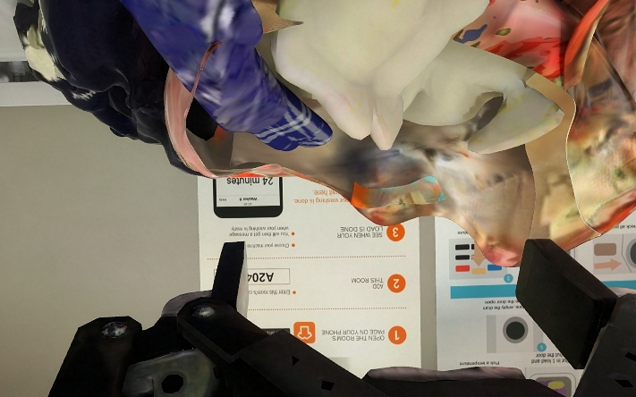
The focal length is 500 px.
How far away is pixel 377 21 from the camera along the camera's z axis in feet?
1.05

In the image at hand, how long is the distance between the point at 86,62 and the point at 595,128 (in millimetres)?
451

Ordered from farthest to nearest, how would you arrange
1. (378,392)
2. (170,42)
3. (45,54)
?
(45,54) > (170,42) > (378,392)

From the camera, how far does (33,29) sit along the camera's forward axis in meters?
0.52

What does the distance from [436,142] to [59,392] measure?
2.046ft

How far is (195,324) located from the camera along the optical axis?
4.09 inches

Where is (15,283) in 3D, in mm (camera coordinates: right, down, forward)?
(-566, 159, 884)

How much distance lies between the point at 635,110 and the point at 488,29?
0.14 meters

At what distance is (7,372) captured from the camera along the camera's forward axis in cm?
87.7

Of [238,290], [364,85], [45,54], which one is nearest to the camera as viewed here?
[238,290]

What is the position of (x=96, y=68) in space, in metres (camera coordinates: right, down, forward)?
(-0.210, -0.122, 0.465)

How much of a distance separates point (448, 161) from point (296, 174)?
21.2 cm

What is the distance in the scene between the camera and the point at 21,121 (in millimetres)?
896

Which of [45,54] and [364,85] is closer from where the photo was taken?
[364,85]

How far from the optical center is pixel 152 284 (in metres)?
0.90

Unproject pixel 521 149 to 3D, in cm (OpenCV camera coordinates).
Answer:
(26.3, -6.2, 67.6)

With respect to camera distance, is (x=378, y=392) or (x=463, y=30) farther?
(x=463, y=30)

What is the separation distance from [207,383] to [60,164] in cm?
91.5

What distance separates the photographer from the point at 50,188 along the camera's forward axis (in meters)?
0.89

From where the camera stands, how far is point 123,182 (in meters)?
0.90

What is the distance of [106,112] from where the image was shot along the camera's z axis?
63.7cm

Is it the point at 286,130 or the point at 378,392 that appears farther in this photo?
the point at 286,130

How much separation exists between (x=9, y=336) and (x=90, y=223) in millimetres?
265
